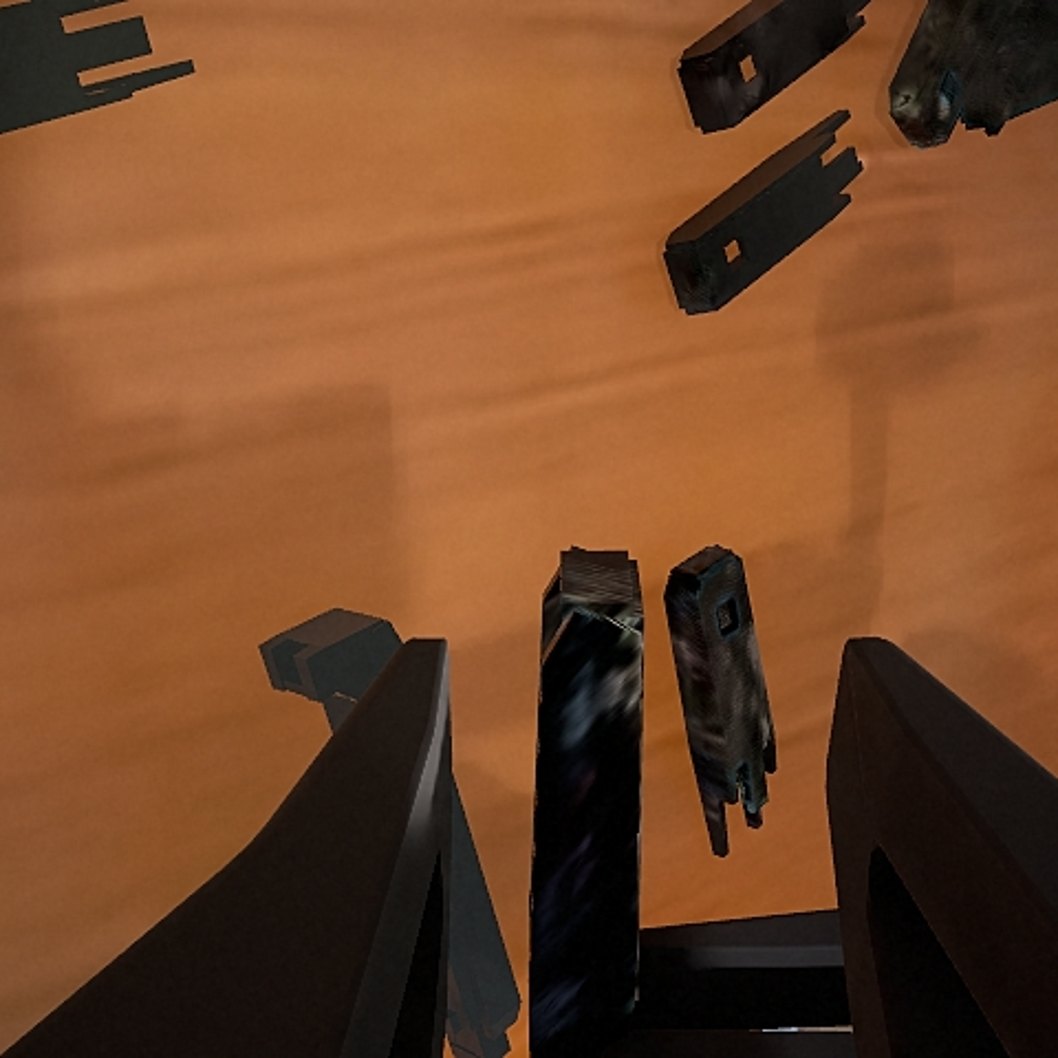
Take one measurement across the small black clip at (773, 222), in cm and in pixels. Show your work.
True size ≈ 1.5 cm
Edge pixels: (740, 178), (795, 250)
Size in the image = √((795 - 740)² + (250 - 178)²) = 91 px
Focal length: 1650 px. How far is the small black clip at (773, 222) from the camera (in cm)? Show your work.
Depth = focal length × true size / size in the image = 1650 × 1.5 / 91 = 27.2 cm
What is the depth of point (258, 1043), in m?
0.064
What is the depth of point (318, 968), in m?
0.069
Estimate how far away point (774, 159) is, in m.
0.287
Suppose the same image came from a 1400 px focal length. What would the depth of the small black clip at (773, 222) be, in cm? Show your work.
Depth = focal length × true size / size in the image = 1400 × 1.5 / 91 = 23.1 cm
